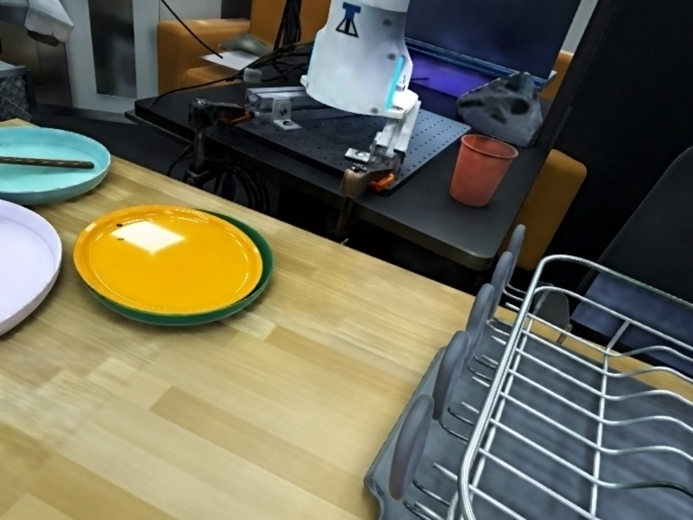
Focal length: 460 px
<question>Is the green plate near (269, 258) nearer the camera than the red cup near (486, 158) is?</question>
<answer>yes</answer>
<question>What's the 3D distance the red cup near (486, 158) to the green plate near (269, 258)? Answer in centimeters.</question>
<answer>32</answer>
<question>I want to know how far the brown spoon near (87, 164) is from the camera. Answer in centimeters.</question>
<answer>59</answer>
<question>If I'm looking through this camera, how far away is the spot at (319, 328)? Answer in centimeters.</question>
<answer>45</answer>
<question>the yellow plate near (116, 246) or the drying rack near (552, 422) nearer to camera</question>
<answer>drying rack</answer>
